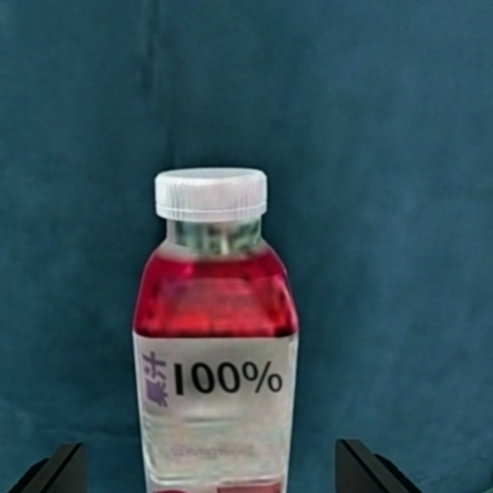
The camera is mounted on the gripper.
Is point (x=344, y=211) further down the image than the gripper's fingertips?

No.

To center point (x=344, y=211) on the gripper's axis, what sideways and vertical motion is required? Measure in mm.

The gripper should go 59 mm to the right and 94 mm up.

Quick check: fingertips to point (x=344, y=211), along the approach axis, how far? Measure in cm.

About 3.3 cm, forward only.

